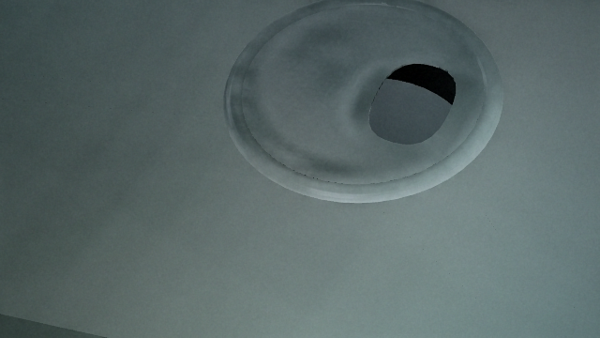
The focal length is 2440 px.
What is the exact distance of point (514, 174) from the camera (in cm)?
58.8

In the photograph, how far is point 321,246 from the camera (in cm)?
57.7

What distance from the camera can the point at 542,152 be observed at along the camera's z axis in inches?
23.30

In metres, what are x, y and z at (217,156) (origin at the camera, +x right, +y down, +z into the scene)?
(-0.020, -0.003, 0.598)

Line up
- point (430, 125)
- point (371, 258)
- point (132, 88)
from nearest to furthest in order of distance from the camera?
1. point (371, 258)
2. point (132, 88)
3. point (430, 125)

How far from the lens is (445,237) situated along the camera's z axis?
0.577 metres

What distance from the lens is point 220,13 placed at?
0.630 metres

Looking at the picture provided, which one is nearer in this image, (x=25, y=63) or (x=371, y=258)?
(x=371, y=258)

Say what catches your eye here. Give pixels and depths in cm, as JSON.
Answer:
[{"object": "grey grommet cap", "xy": [295, 76], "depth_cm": 61.2}]

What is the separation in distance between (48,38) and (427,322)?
0.135 m

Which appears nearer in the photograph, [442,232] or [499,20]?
[442,232]

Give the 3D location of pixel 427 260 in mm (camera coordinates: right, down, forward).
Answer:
(30, 21, 572)

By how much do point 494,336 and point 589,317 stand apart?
0.073 feet

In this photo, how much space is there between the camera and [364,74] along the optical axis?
2.003 feet

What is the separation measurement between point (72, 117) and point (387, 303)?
0.099 meters

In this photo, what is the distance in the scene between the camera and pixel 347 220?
58.2cm

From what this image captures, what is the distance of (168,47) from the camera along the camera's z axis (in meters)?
0.623
